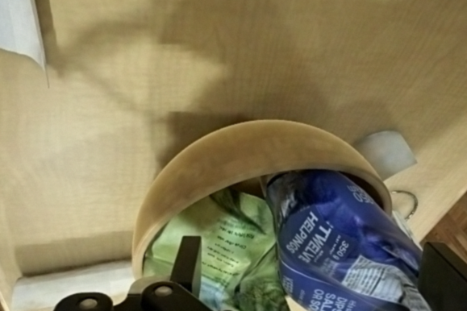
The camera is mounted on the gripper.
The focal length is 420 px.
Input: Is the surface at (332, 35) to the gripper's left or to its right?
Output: Right
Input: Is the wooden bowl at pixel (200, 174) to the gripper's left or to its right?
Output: Left
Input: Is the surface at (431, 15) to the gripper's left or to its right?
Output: Right
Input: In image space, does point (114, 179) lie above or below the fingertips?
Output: Above
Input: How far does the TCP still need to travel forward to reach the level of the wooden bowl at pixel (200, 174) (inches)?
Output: 6.9 in
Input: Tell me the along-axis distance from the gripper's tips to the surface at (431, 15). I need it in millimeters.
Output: 284 mm
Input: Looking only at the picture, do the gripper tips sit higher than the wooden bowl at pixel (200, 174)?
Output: No
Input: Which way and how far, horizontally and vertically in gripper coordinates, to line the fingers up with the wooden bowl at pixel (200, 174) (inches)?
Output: 2.4 in left, then 0.8 in down
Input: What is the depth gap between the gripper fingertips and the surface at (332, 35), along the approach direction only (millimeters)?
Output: 271 mm
